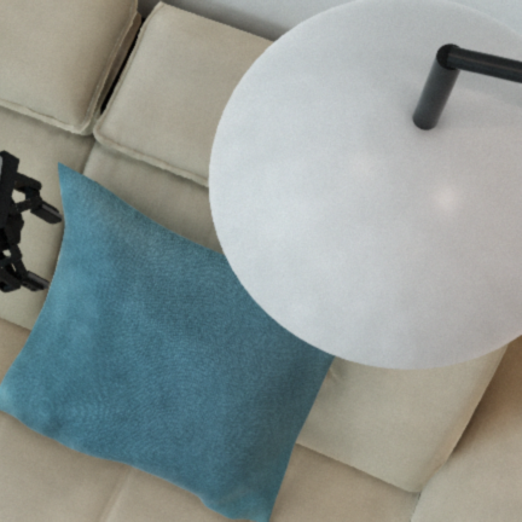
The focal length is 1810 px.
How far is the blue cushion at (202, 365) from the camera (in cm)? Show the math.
Actual size: about 38.9 cm
Opposite edges: (46, 297), (309, 413)
Size in pixels = sqrt((309 - 46)^2 + (413 - 297)^2) = 287 px
Depth = focal length * actual size / size in pixels = 1810 * 38.9 / 287 = 245.3 cm
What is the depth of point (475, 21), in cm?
173.4
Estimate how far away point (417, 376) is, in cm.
238.9
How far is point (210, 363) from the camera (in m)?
2.320
